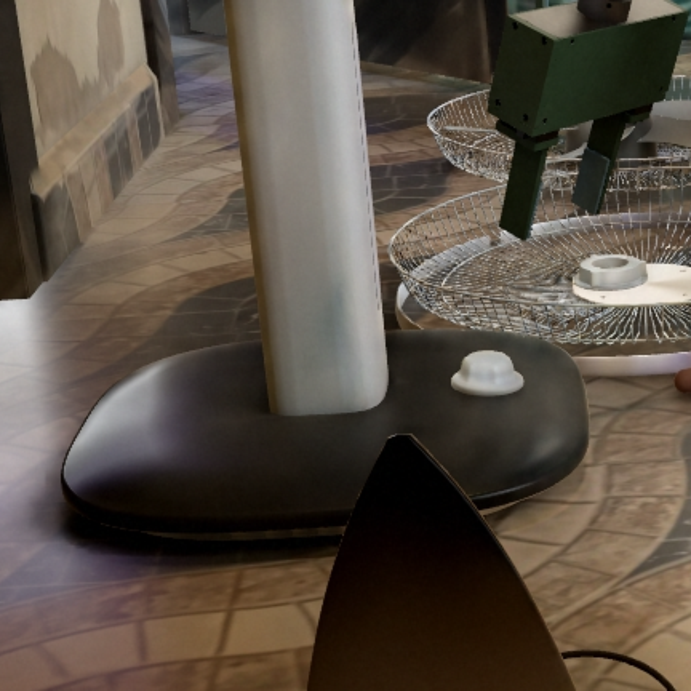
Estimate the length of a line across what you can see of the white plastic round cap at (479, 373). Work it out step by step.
True span ≈ 4.4 cm
Opposite edges: (455, 373), (519, 373)
Apparent span = 519 - 455 = 64 px
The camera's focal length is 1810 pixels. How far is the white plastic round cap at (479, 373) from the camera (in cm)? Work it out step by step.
Distance = focal length × true span / apparent span = 1810 × 4.4 / 64 = 124.4 cm
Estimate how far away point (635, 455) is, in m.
1.227
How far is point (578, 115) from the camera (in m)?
1.243
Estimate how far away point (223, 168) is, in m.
2.096
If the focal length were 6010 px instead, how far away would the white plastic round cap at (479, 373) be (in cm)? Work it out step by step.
Distance = focal length × true span / apparent span = 6010 × 4.4 / 64 = 413.2 cm
